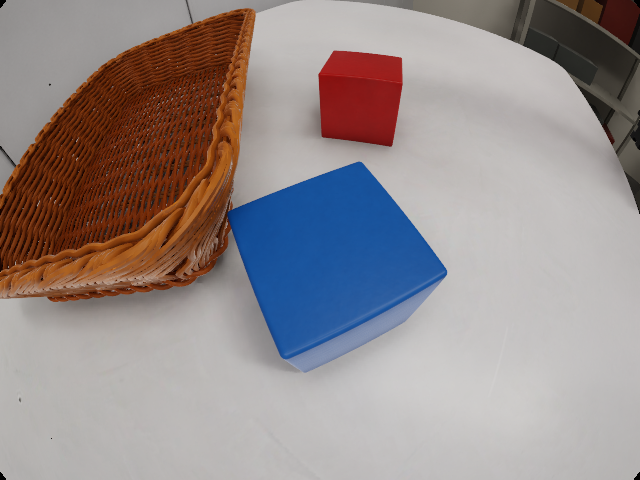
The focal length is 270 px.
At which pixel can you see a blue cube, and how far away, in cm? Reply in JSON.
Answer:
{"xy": [321, 274], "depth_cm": 6.9}

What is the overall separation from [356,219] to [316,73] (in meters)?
0.225

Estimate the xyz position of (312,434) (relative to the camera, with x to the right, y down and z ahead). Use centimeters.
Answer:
(-0.3, 7.5, 8.7)

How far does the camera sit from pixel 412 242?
72mm

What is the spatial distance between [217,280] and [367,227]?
0.082 metres

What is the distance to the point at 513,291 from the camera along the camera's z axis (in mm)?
112

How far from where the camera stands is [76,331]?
0.107 m

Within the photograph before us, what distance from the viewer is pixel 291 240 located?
0.244 ft

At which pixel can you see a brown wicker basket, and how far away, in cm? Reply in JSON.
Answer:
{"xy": [180, 243], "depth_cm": 6.7}

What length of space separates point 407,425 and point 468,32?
62.3 centimetres

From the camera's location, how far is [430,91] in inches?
8.40

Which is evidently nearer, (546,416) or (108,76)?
(546,416)

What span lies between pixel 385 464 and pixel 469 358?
0.057 meters

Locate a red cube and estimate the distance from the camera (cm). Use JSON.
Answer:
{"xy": [368, 118], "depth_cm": 15.4}

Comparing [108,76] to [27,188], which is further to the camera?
[108,76]

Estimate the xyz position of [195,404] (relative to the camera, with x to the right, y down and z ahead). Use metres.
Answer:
(-0.053, 0.070, 0.093)

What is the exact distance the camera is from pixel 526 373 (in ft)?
0.295

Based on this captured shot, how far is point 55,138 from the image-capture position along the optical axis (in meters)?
0.134

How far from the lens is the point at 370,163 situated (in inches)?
6.31

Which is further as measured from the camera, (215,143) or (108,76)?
(108,76)
